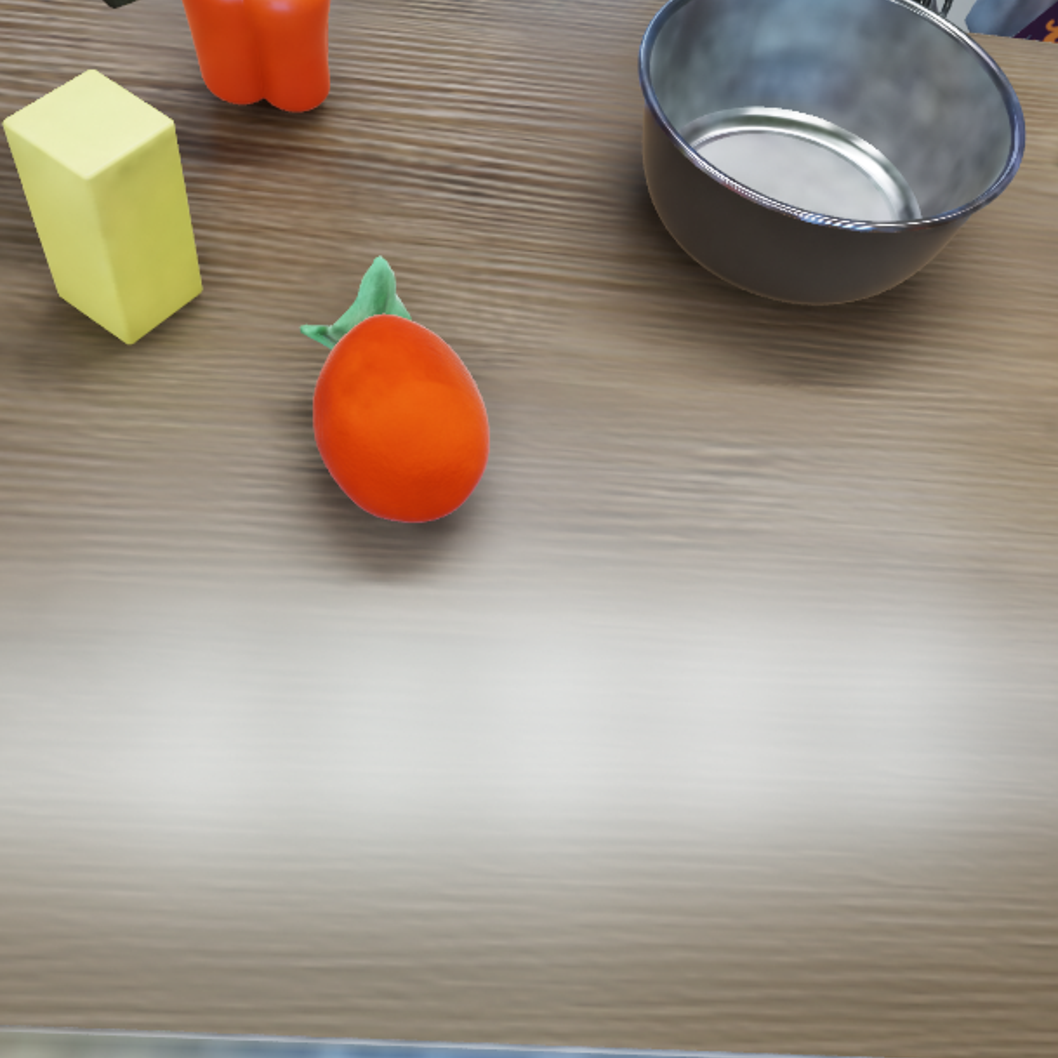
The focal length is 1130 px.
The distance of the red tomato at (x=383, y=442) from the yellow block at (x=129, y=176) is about 3.7in.
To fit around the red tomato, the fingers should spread 1.7in.
